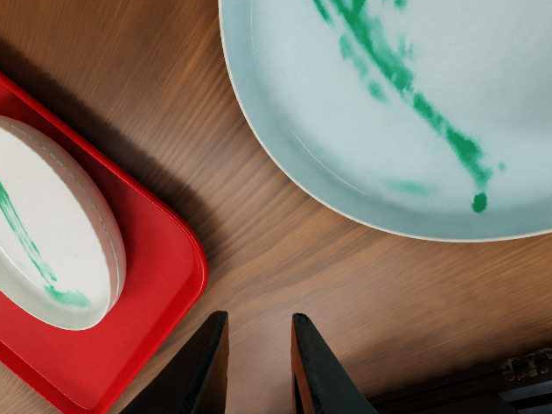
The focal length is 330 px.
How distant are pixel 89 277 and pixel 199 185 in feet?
0.458

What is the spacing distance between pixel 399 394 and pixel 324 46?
0.216 metres

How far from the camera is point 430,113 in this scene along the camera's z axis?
5.74 inches

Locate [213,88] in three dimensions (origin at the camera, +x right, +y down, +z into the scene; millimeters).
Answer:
(-35, -65, 179)

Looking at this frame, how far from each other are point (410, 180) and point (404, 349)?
117mm

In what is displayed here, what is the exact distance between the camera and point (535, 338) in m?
0.183

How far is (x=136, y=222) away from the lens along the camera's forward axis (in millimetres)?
240

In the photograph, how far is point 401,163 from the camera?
15.9 cm

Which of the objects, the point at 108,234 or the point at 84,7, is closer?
the point at 84,7

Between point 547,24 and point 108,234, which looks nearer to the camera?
point 547,24

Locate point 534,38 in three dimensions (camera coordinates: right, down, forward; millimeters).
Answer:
(94, -62, 124)

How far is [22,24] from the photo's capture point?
20.1 centimetres

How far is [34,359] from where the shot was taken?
0.417 metres

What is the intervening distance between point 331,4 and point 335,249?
0.126 meters

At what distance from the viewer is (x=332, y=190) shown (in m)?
0.166

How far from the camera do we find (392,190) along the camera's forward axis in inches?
6.48

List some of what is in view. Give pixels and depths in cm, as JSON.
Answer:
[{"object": "plate", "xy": [104, 217], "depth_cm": 21.9}]

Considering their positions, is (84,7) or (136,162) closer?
(84,7)
